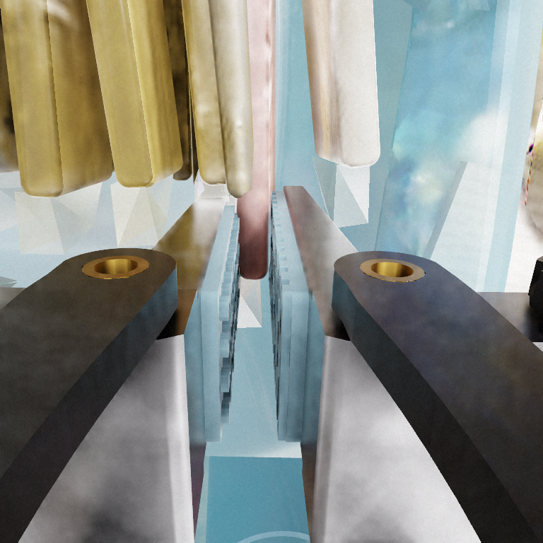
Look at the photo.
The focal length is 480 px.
From the lens, the spot at x=129, y=446 is about 4.5 cm away.
The z-distance from the camera to the spot at x=259, y=59 is 8.6 cm.
Seen from the camera, of the spot at x=340, y=377 and the spot at x=34, y=162 the further one is the spot at x=34, y=162.
As far as I can tell, the spot at x=336, y=56 is 8.7 cm from the camera.
Taking depth into account, the spot at x=336, y=56 and the spot at x=129, y=446 are 7.4 cm apart.
